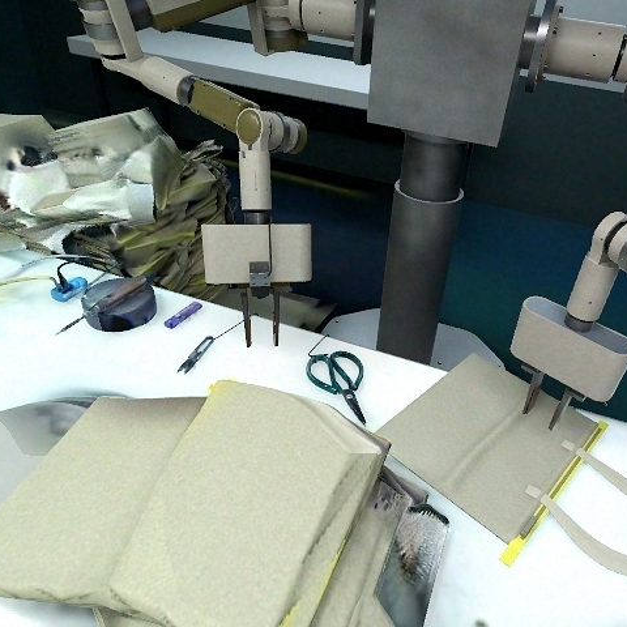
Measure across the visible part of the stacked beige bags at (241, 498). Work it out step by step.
Actual size ≈ 22.7 cm
Endpoints: (192, 608), (290, 393)
Size in the image = √((290 - 192)² + (608 - 393)²) = 236 px
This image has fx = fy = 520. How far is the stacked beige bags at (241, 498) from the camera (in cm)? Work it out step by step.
Distance = focal length × actual size / size in the image = 520 × 22.7 / 236 = 50.0 cm
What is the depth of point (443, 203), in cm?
111.5
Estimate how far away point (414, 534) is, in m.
0.593
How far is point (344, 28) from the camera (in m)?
1.006
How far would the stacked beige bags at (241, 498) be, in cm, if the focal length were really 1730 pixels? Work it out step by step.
Distance = focal length × actual size / size in the image = 1730 × 22.7 / 236 = 166.4 cm
